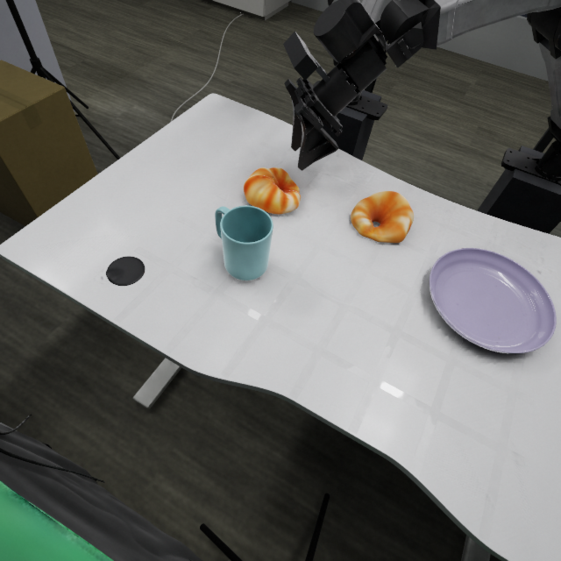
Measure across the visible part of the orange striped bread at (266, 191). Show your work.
Physical span ≈ 10.9 cm
Edge pixels: (243, 191), (299, 191)
Apparent span = 299 - 243 = 56 px
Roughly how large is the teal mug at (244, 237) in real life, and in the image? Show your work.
Physical span ≈ 11.5 cm
Edge pixels: (243, 206), (246, 280)
Apparent span = √((246 - 243)² + (280 - 206)²) = 74 px
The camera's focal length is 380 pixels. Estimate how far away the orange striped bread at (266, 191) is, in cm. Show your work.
Distance = focal length · physical span / apparent span = 380 · 10.9 / 56 = 74.0 cm
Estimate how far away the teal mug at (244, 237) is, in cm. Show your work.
Distance = focal length · physical span / apparent span = 380 · 11.5 / 74 = 59.1 cm
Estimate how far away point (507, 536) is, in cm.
43.7
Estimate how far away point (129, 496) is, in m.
1.02
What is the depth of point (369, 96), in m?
0.99
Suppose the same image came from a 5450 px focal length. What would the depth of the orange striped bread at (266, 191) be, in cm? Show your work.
Distance = focal length · physical span / apparent span = 5450 · 10.9 / 56 = 1060.8 cm
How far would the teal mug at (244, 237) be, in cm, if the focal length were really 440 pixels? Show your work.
Distance = focal length · physical span / apparent span = 440 · 11.5 / 74 = 68.4 cm
